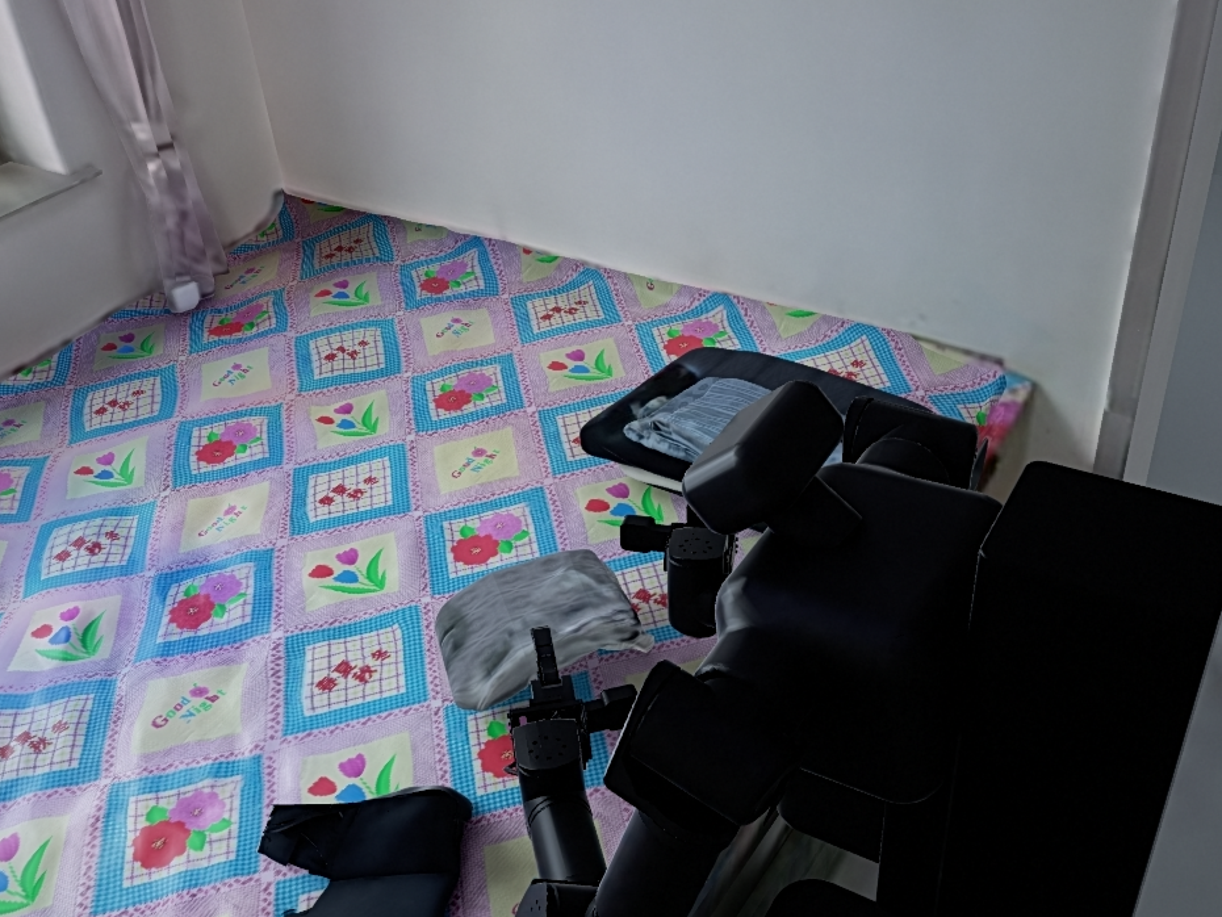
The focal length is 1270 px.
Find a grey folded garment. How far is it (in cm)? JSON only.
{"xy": [497, 650], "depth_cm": 181.7}
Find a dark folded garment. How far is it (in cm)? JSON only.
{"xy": [379, 882], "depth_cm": 161.8}
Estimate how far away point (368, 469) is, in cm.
239.5
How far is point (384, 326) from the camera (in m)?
2.833
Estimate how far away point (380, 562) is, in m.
2.175
